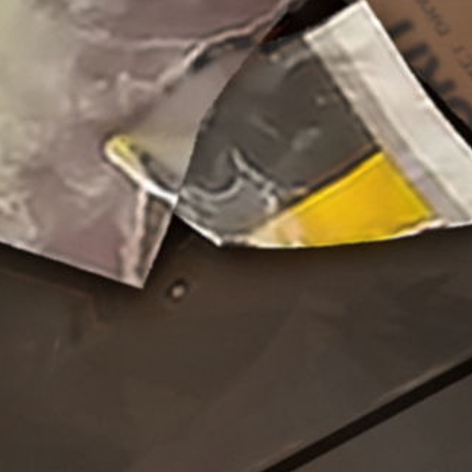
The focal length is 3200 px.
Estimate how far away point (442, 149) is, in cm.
73.6
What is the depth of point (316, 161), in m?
0.737
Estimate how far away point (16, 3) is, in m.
0.747
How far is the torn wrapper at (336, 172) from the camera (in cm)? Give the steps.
Real span: about 5.7 cm
Edges: (240, 246), (432, 101)
Span in the image = sqrt((432 - 240)^2 + (246 - 101)^2) = 241 px
Distance from the camera = focal length * real span / span in the image = 3200 * 5.7 / 241 = 75.7 cm
